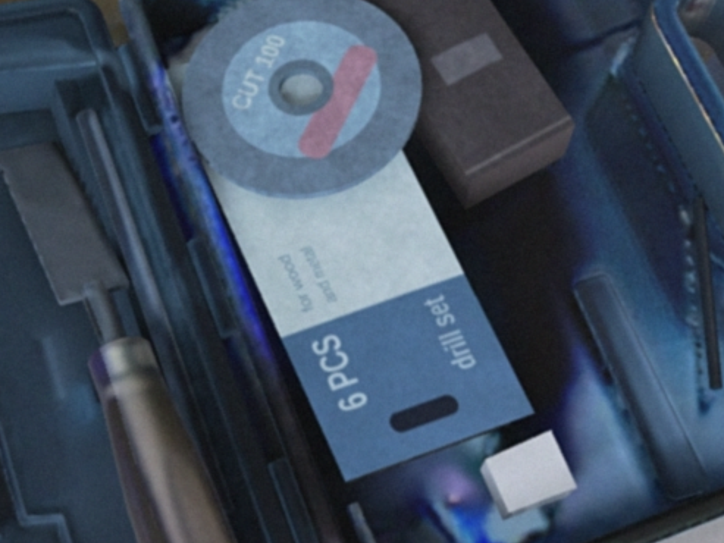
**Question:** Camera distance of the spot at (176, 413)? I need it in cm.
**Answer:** 34.8 centimeters.

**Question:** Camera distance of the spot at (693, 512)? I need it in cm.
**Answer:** 35.2 centimeters.

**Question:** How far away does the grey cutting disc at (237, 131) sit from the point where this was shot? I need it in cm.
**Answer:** 40.3 centimeters.

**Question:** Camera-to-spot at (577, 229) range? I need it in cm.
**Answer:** 42.2 centimeters.

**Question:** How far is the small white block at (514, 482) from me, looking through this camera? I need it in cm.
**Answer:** 37.1 centimeters.

